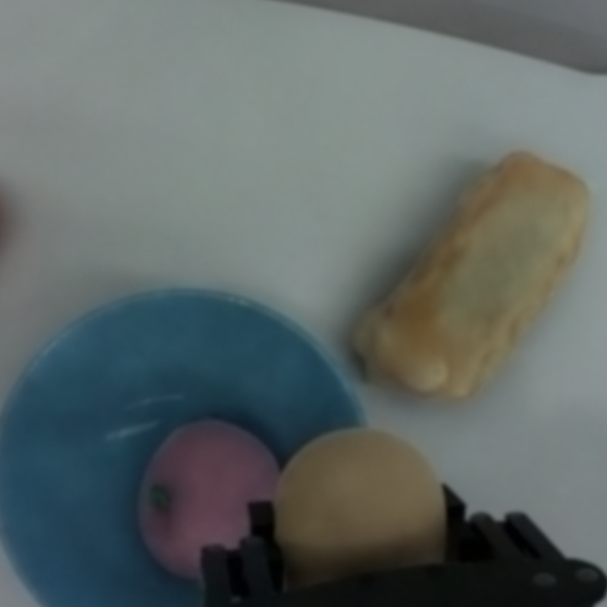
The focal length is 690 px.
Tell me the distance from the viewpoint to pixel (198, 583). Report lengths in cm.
It's 29.4 centimeters away.
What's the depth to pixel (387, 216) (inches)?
Maybe 14.6 inches.
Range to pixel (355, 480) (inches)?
I'd estimate 6.9 inches.
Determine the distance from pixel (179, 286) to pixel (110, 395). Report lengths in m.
Around 0.071 meters, point to point.
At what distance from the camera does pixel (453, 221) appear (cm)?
Its depth is about 33.4 centimeters.
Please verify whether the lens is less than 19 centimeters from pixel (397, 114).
No.
